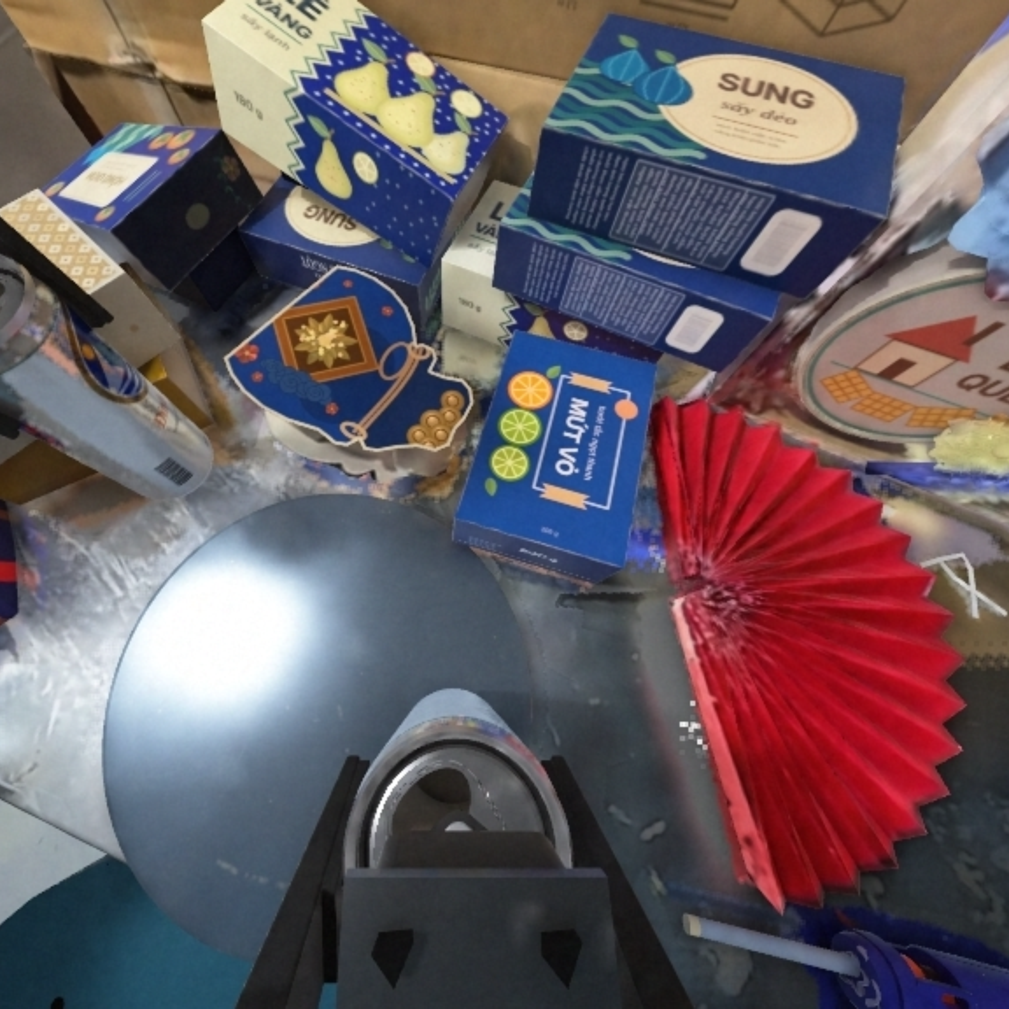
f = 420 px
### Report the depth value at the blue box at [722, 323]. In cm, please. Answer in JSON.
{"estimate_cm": 22.6}

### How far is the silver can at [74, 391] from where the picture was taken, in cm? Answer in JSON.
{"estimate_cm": 17.4}

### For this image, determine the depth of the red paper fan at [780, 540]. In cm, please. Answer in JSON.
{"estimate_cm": 27.1}

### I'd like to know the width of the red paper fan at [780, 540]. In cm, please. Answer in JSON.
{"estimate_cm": 15.7}

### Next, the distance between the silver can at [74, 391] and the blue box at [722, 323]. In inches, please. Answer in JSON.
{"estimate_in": 12.2}

